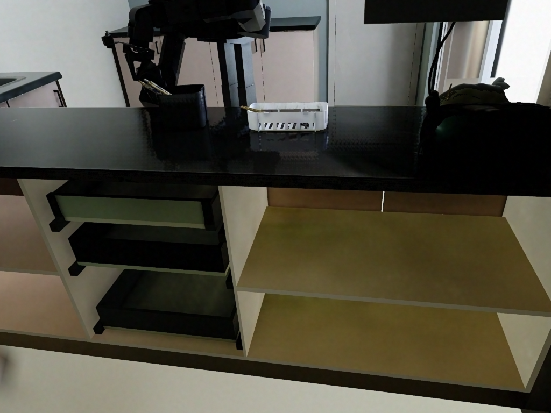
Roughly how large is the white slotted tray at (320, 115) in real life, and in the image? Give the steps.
Actual size ~ 25.1 cm
Opposite edges: (247, 116), (327, 116)
Apparent size = 327 - 247 = 80 px
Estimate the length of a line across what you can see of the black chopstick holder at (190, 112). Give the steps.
Actual size ~ 15.7 cm
Opposite edges: (159, 109), (206, 105)
Apparent size = sqrt((206 - 159)**2 + (109 - 105)**2) = 47 px
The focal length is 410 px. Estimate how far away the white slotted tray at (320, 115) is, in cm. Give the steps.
Distance = focal length * actual size / apparent size = 410 * 25.1 / 80 = 128.6 cm
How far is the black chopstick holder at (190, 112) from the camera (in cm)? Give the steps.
Distance = focal length * actual size / apparent size = 410 * 15.7 / 47 = 137.0 cm
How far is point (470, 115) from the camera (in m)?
0.906
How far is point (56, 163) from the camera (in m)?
1.181
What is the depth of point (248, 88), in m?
1.833
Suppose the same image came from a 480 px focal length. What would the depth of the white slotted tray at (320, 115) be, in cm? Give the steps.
Distance = focal length * actual size / apparent size = 480 * 25.1 / 80 = 150.6 cm
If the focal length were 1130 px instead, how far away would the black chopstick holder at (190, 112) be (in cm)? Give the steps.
Distance = focal length * actual size / apparent size = 1130 * 15.7 / 47 = 377.5 cm
